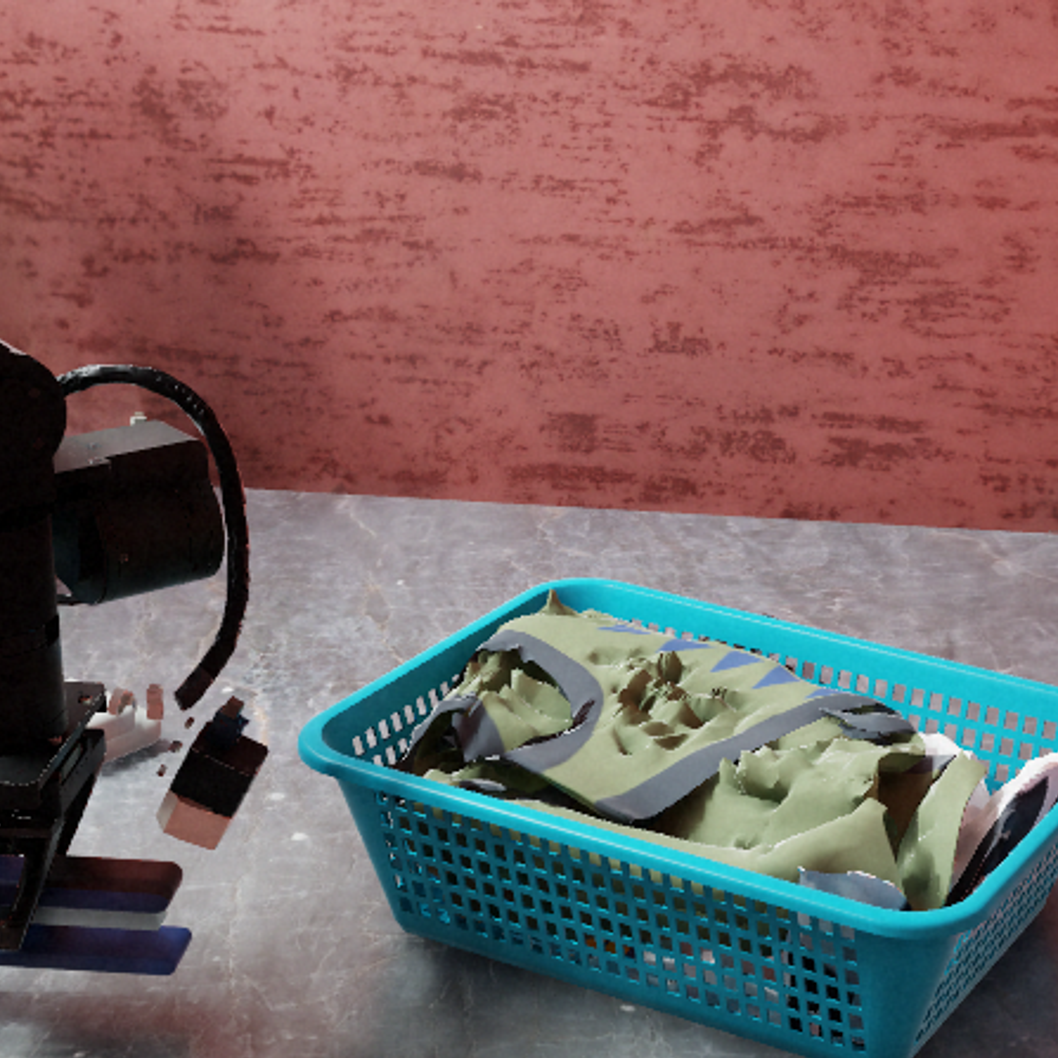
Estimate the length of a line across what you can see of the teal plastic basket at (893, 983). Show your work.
Physical size ≈ 36.3 cm
Edge pixels: (312, 718), (1045, 902)
Size in the image = √((1045 − 312)² + (902 − 718)²) = 756 px
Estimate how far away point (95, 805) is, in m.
1.35
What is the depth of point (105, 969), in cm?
114.8
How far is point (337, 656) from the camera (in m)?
1.54
